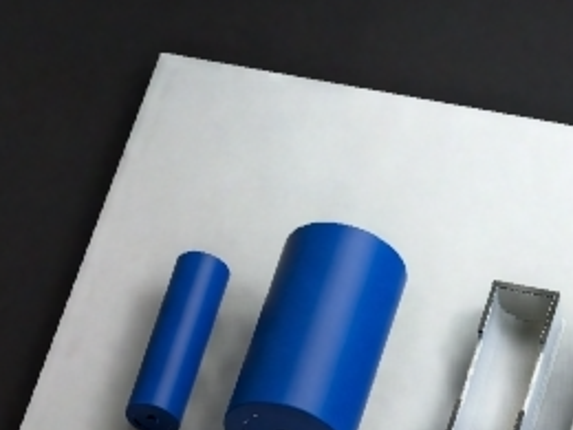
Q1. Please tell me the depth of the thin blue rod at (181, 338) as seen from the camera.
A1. 1.24 m.

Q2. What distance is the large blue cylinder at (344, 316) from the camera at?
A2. 1.22 m.

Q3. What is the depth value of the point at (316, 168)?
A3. 1.29 m.

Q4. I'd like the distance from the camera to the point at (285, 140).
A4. 1.29 m.

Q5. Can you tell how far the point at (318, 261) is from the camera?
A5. 1.23 m.

